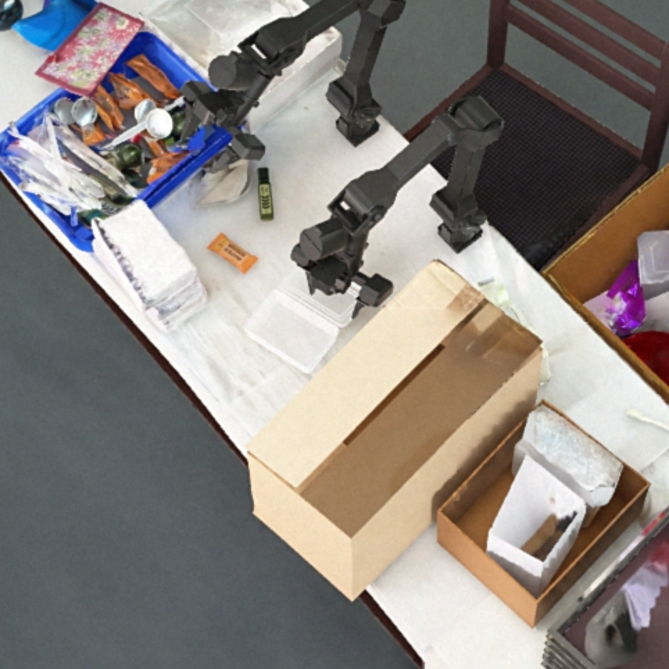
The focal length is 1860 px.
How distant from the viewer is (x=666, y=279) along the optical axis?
3.698 m

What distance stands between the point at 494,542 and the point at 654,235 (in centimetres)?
92.0

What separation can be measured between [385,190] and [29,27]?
965mm

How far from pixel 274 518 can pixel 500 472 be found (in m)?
0.419

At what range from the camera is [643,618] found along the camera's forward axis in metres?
3.021

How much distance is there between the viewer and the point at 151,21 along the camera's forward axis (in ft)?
12.208

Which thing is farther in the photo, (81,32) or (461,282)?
(81,32)

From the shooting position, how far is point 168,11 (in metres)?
3.737

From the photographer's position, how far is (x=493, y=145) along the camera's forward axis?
399.7 centimetres

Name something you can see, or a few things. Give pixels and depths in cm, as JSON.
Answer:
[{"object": "pink patterned rectangle", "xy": [108, 25], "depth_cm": 369.9}, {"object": "wrapped pack", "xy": [154, 269], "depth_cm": 337.9}, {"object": "large brown cardboard box", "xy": [410, 400], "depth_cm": 307.8}, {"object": "clear pouch", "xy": [226, 13], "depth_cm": 371.9}]

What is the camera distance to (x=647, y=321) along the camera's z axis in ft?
12.166

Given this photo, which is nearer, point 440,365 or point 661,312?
point 440,365

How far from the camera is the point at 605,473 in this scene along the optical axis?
10.331 feet

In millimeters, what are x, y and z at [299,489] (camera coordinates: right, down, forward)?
(-58, 253, 3033)

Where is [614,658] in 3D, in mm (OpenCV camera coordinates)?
(454, 526, 2996)

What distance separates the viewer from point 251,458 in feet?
10.114

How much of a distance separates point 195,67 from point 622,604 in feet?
4.496
